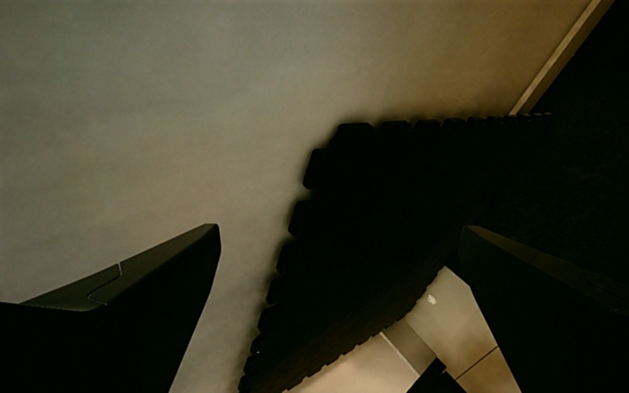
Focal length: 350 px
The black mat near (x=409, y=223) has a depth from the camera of 21.2 inches.
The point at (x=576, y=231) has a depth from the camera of 27.8 inches.
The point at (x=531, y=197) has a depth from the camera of 29.5 inches.
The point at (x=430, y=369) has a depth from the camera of 38.5 inches.
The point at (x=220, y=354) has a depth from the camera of 18.3 inches.
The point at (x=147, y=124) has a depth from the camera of 7.0 inches.
